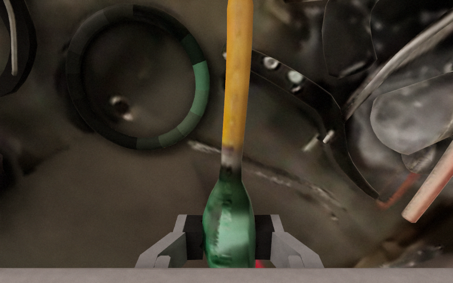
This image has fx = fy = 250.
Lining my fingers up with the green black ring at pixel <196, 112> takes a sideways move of 23 mm left.
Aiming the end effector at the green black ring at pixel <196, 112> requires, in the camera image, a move up.
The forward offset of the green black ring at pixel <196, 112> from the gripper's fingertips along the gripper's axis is 54 mm.
